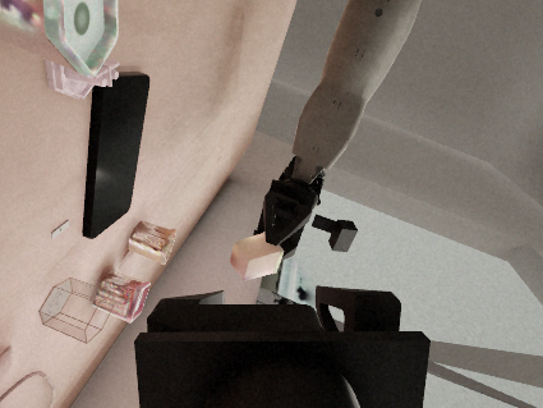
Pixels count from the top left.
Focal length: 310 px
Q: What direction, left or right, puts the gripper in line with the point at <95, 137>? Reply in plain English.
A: In the photo, the point at <95, 137> is found to the left of the gripper.
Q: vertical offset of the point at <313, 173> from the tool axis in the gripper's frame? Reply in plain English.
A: From the hand camera's perspective, the point at <313, 173> is offset from the gripper centerline by 7 centimetres up.
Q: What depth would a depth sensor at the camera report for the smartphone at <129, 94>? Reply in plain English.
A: From the look of it, the smartphone is 25 centimetres from the camera.
